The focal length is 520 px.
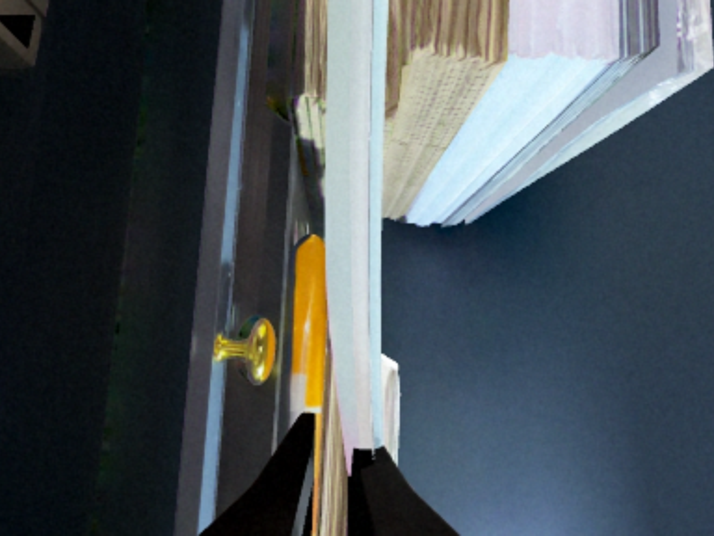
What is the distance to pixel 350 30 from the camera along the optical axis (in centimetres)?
6.3

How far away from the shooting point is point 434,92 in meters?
0.250

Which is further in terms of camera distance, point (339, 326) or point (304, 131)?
point (304, 131)

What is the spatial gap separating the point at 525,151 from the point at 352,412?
0.271 meters

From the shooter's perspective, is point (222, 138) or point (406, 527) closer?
point (406, 527)

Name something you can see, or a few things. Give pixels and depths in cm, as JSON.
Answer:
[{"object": "plastic packet", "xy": [354, 198], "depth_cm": 7.2}]

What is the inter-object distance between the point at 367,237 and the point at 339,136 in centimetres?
1.4

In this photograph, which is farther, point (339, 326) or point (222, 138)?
point (222, 138)

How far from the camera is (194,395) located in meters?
0.205

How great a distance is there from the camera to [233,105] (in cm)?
22.4

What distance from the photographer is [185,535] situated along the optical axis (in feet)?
0.650

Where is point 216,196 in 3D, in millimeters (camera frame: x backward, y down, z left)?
(-215, -30, 58)

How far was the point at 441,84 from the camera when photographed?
0.789 ft

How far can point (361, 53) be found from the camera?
64 mm

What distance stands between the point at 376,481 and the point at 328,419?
16.2 centimetres

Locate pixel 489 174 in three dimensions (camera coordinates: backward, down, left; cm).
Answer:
(-36.8, -6.5, -9.2)

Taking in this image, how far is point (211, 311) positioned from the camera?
0.686ft

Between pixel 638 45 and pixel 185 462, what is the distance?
0.247 m
